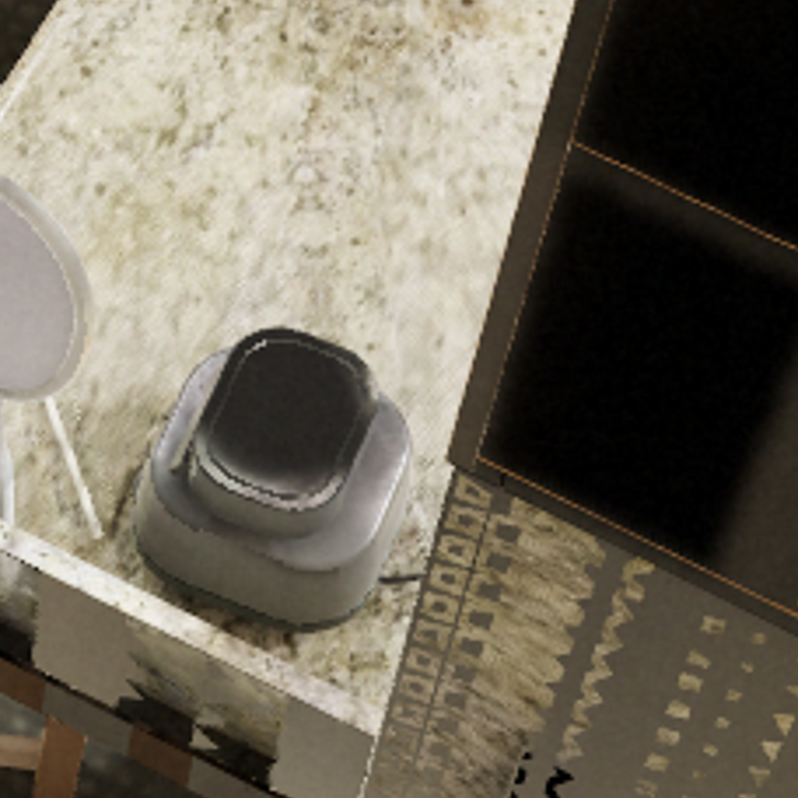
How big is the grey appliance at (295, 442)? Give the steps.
True size ≈ 18.9 cm
Endpoints: (222, 608), (338, 346)
Size in the image = sqrt((338 - 222)^2 + (608 - 346)^2) = 287 px
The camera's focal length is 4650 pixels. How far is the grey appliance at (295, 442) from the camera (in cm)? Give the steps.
Distance = focal length * true size / size in the image = 4650 * 18.9 / 287 = 306.2 cm
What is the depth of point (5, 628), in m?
3.10
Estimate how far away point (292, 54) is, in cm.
329.0
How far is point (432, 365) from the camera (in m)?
3.17
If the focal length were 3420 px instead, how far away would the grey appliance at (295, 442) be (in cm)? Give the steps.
Distance = focal length * true size / size in the image = 3420 * 18.9 / 287 = 225.2 cm
